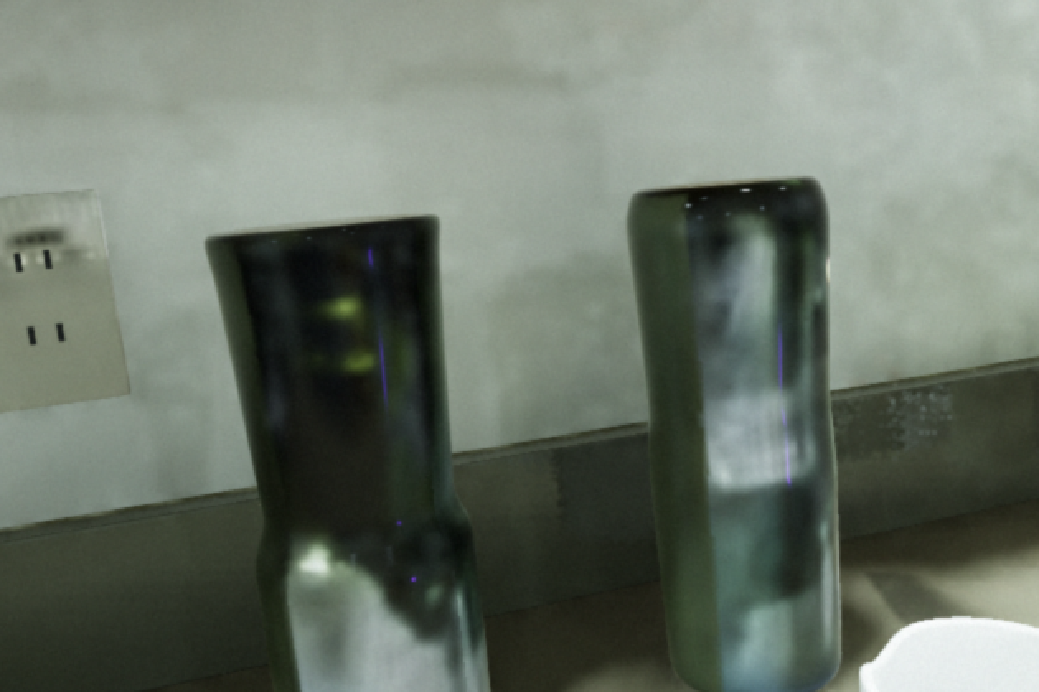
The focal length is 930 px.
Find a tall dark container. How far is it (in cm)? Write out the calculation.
Pixel: (376, 498)
Endpoints: (264, 526), (463, 504)
Span in pixels = sqrt((463 - 264)**2 + (526 - 504)**2) = 200 px
Physical span ~ 8.7 cm
Distance = focal length * physical span / span in pixels = 930 * 8.7 / 200 = 40.5 cm
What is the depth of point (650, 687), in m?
0.480
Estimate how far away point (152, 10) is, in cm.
50.2
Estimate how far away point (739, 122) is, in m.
0.606
